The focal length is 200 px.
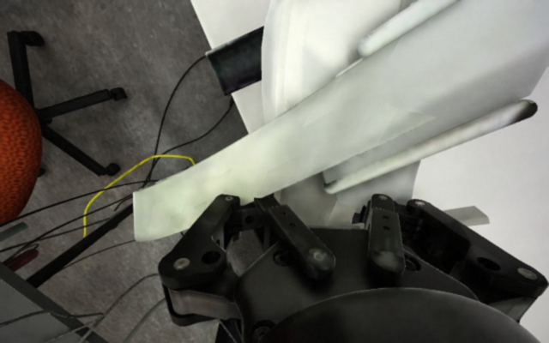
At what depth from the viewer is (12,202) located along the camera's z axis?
0.589 metres

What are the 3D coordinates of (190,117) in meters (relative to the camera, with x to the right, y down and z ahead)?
(-0.404, -0.256, 0.975)

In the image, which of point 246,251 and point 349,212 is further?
point 246,251

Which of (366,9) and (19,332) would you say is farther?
(19,332)

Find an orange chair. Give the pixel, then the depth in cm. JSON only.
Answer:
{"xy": [16, 109], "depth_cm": 50.5}

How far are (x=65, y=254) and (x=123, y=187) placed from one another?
517 millimetres

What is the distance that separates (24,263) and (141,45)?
85.6 cm

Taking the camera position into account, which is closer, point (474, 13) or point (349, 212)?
point (474, 13)

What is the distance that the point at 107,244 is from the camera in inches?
45.97

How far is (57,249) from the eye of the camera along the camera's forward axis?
45.86 inches

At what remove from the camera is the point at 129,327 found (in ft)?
4.489

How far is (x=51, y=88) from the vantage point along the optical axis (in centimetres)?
91.3

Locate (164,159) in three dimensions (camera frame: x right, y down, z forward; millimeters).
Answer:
(-557, -63, 1030)

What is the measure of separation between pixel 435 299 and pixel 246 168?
9.3 centimetres

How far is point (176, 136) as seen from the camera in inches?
39.33

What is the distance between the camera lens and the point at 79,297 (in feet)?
4.184

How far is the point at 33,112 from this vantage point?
1.771ft

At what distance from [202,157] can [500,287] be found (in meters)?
1.068
